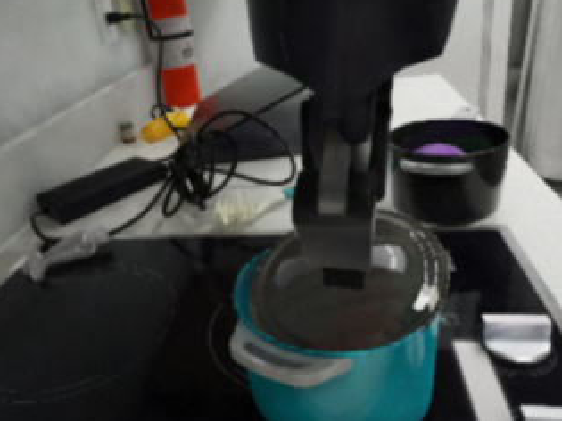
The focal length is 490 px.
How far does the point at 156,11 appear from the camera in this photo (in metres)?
0.983

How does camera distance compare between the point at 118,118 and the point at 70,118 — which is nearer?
the point at 70,118

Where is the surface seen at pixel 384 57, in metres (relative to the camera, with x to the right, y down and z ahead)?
(0.032, -0.048, 0.157)

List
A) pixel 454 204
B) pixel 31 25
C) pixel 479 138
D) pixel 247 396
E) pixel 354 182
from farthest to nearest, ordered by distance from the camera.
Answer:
pixel 31 25
pixel 479 138
pixel 454 204
pixel 247 396
pixel 354 182

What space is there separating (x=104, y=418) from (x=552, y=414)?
0.837 ft

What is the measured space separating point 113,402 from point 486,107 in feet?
3.683

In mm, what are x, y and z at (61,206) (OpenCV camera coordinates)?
(-270, -6, 570)

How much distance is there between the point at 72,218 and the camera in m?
0.583

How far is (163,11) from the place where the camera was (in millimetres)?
980

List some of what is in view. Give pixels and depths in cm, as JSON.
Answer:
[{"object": "teal pot", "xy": [371, 407], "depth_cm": 24.9}, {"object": "fire extinguisher", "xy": [179, 45], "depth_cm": 101.5}]

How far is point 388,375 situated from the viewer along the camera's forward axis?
0.242 metres

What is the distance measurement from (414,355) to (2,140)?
554 millimetres

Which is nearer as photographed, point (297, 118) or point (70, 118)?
point (70, 118)

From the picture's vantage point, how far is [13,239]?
55.4cm

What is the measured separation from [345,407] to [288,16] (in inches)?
7.30

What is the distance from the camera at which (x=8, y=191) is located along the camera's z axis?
0.552m

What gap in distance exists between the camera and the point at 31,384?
13.15 inches

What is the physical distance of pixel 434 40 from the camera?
0.164m
